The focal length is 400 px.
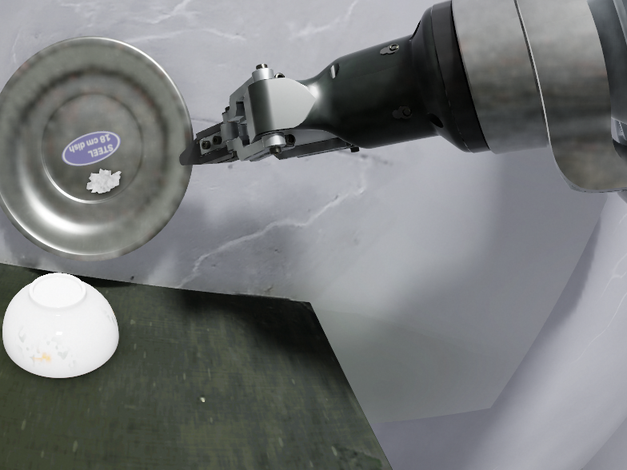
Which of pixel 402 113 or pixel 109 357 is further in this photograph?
pixel 109 357

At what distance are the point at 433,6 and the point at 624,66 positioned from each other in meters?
0.080

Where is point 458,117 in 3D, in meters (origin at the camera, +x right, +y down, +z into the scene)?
(0.054, -0.045, 0.141)

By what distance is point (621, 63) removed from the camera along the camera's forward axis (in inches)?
4.34

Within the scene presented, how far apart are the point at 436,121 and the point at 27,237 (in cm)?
28.4

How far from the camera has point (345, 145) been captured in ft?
0.748

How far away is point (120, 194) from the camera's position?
0.924 ft

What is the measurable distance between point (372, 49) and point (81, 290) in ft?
0.747

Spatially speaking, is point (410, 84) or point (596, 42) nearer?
point (596, 42)

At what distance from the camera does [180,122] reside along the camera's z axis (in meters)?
0.259

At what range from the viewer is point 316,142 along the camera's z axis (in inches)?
9.08

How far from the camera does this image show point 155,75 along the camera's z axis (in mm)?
243

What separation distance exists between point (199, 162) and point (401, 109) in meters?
0.142

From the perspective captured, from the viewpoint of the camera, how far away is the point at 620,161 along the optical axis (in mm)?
122

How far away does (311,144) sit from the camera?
231mm

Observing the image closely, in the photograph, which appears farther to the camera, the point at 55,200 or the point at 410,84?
the point at 55,200

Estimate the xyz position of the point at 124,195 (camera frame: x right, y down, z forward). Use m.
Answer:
(-0.144, -0.030, 0.283)
